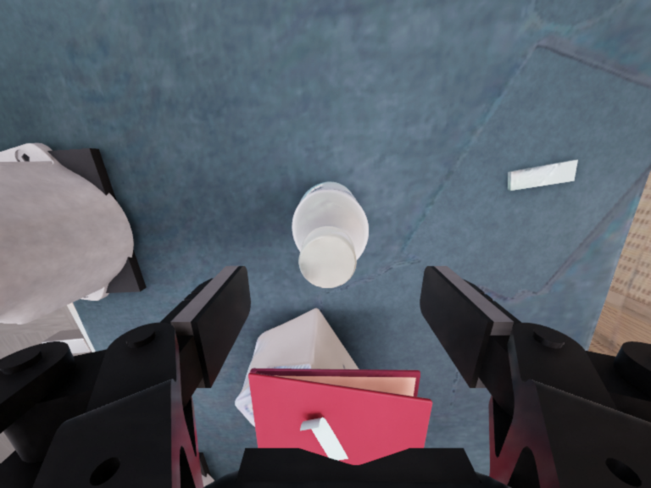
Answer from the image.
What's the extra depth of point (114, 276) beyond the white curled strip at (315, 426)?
~0.092 meters
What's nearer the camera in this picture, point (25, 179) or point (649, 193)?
point (25, 179)
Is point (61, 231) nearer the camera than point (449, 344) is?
no
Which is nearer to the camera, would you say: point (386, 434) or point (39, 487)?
point (39, 487)
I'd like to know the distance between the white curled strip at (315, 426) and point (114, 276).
~0.293 meters
